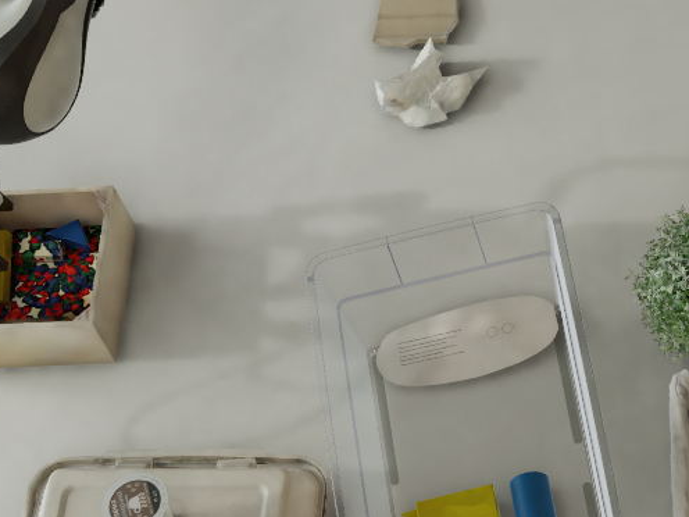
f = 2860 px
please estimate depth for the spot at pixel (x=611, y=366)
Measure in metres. 2.19 m.
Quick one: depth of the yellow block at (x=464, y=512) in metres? 2.12 m.
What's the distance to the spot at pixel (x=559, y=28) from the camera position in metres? 2.37 m.
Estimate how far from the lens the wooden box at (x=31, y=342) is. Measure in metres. 2.28 m.
